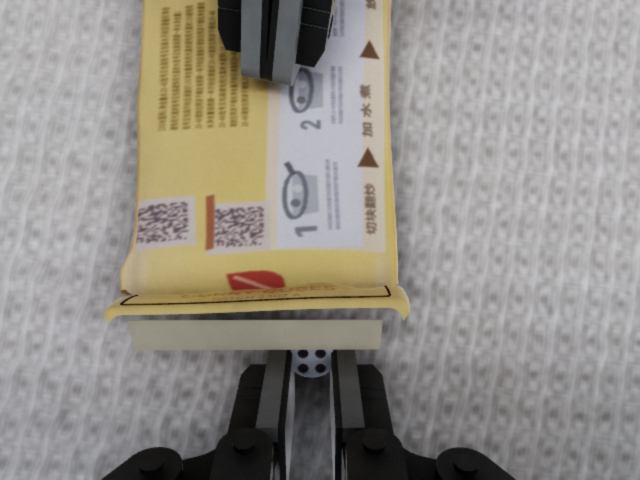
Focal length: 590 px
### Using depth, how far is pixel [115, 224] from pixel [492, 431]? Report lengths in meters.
0.130 m

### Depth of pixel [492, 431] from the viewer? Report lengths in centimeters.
17.6 cm

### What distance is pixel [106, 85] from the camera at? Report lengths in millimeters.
189 mm

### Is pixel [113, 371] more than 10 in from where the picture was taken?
No

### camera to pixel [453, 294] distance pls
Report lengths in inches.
7.1 in

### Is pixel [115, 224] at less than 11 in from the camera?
Yes

